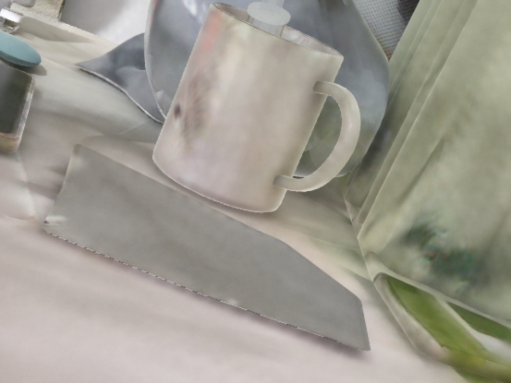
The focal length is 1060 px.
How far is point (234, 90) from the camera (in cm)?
60.3
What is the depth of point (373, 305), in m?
0.556
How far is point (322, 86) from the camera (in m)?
0.606
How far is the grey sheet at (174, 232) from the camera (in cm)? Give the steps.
Physical size ≈ 16.3 cm
Edge pixels: (62, 187), (363, 308)
Apparent size = √((363 - 62)² + (308 - 187)²) = 324 px
Distance = focal length · physical size / apparent size = 1060 · 16.3 / 324 = 53.3 cm
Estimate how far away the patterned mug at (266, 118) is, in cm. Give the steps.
Physical size ≈ 11.0 cm
Edge pixels: (178, 85), (352, 152)
Apparent size = √((352 - 178)² + (152 - 85)²) = 186 px
Distance = focal length · physical size / apparent size = 1060 · 11.0 / 186 = 62.7 cm
